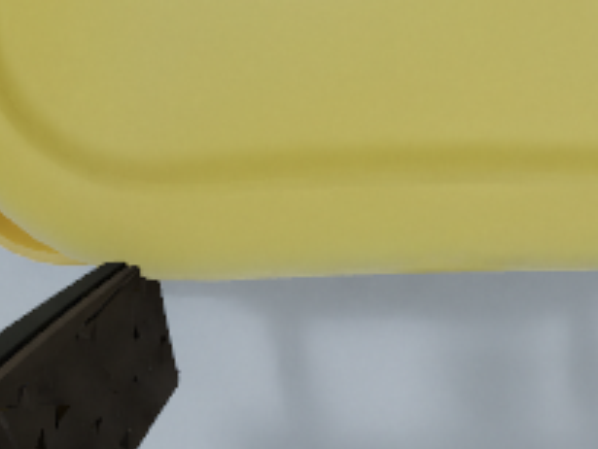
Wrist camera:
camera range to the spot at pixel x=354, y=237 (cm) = 7
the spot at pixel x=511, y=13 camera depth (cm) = 6
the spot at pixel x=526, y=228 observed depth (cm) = 7
